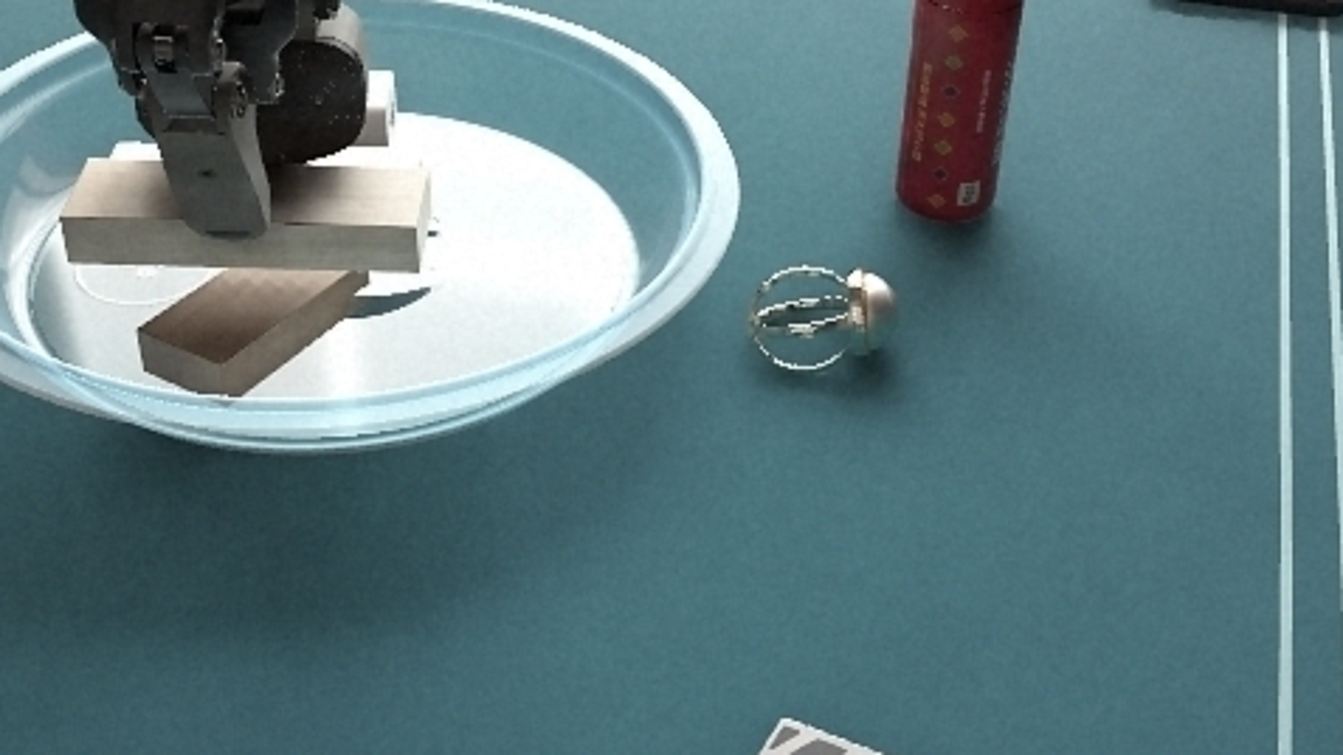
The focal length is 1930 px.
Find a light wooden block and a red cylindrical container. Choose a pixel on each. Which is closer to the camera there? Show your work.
Light wooden block: pixel (130, 195), depth ≈ 50.3 cm
Red cylindrical container: pixel (950, 136), depth ≈ 59.3 cm
Compare the depths: 50.3 < 59.3
Answer: light wooden block
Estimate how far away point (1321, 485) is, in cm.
52.8
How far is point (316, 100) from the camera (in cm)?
51.2
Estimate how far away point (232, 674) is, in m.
0.44
